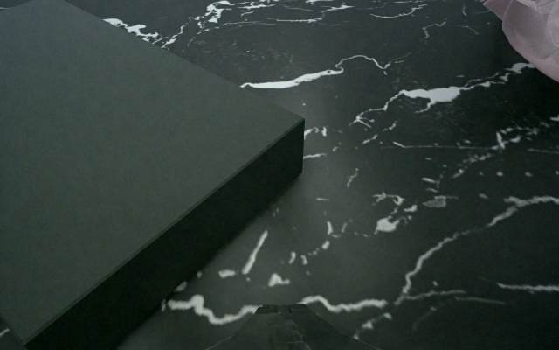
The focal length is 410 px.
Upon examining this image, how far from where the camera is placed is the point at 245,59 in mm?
213

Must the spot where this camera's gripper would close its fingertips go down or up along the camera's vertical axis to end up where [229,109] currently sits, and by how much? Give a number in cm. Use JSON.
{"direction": "up", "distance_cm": 5.0}

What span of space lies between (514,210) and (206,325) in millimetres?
110

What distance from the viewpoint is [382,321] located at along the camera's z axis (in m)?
0.11

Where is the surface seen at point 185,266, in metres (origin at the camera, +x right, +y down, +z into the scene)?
(-0.027, 0.026, 0.117)

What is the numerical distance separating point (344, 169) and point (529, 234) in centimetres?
6.5

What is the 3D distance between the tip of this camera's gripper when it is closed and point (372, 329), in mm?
33

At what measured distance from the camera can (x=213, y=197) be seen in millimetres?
112

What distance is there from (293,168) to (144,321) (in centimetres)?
6.7

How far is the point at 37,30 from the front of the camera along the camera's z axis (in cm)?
17.7

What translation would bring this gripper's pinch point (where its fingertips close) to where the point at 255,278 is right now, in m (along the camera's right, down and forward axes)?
(-0.009, 0.003, 0.028)

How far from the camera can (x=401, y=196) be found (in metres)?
0.15

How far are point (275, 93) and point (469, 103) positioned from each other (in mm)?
88

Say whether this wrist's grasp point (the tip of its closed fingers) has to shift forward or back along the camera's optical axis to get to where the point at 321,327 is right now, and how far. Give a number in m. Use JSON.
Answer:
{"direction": "back", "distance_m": 0.028}

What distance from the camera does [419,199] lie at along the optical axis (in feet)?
0.48

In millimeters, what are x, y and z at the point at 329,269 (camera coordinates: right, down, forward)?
(15, 29, 126)

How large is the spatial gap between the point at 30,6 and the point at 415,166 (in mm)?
191

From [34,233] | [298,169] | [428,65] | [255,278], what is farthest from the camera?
[428,65]

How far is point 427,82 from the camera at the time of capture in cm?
19.7

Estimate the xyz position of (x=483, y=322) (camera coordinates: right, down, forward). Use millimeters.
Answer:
(57, 41, 114)

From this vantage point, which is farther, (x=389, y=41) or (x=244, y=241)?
(x=389, y=41)

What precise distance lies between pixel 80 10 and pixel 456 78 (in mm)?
182

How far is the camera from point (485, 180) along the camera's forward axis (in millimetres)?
152

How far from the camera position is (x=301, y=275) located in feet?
0.41

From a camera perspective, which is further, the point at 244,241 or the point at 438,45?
the point at 438,45

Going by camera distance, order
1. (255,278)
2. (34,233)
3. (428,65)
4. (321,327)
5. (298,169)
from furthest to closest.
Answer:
(428,65), (298,169), (255,278), (34,233), (321,327)
